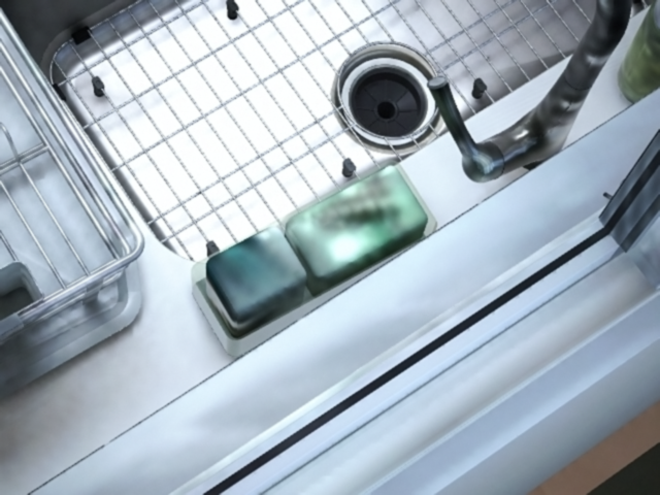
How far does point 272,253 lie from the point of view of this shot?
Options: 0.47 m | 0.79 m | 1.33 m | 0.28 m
1.33 m
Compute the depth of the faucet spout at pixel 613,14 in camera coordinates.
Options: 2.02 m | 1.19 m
1.19 m
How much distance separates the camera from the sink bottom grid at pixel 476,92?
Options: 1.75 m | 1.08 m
1.75 m
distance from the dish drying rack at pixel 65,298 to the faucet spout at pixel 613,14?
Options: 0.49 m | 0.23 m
0.49 m
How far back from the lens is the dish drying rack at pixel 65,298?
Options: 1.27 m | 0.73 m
1.27 m
